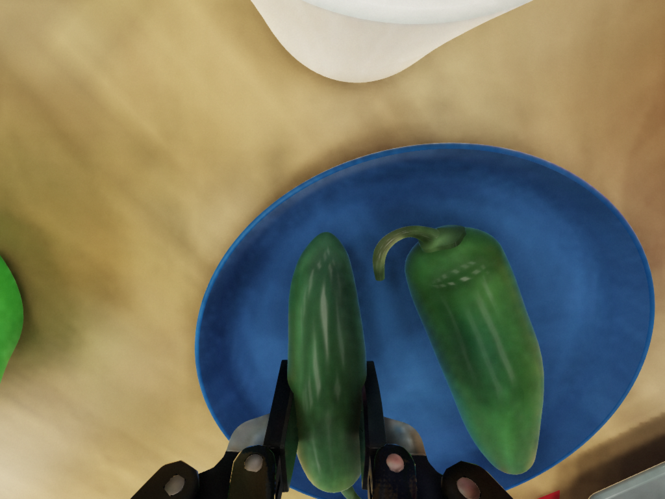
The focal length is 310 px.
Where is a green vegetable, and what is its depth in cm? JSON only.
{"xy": [325, 297], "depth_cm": 10.1}
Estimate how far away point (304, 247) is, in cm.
12.8
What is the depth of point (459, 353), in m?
0.108
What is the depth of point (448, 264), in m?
0.095
